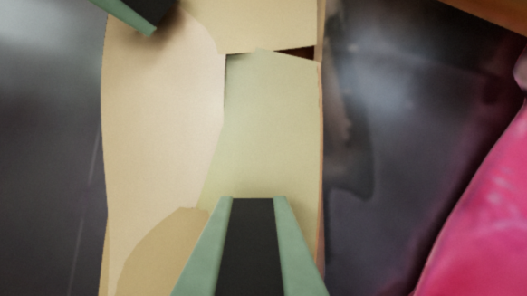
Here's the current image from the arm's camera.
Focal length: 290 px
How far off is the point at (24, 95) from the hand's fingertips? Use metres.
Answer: approx. 0.332 metres
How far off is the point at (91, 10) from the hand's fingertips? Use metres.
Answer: approx. 0.296 metres
